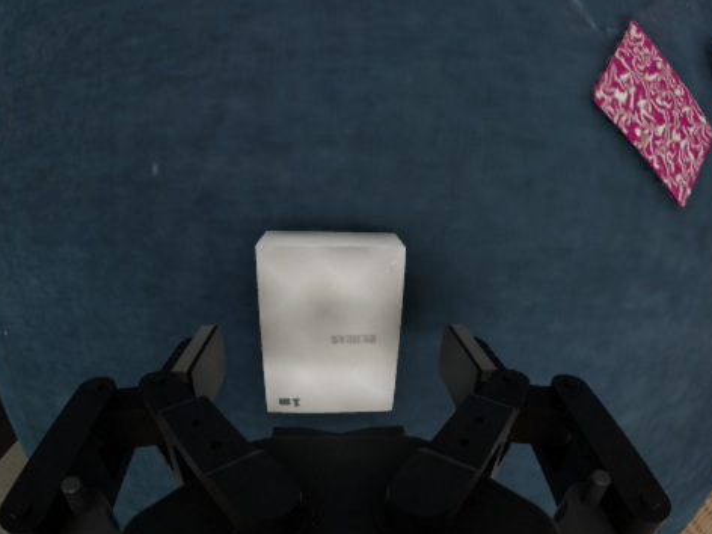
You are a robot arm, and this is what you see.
The vector from the small white box near 320,311 to the pink patterned box near 656,127 has a length of 19.3 centimetres.
The small white box near 320,311 has a width of 5.5 centimetres.
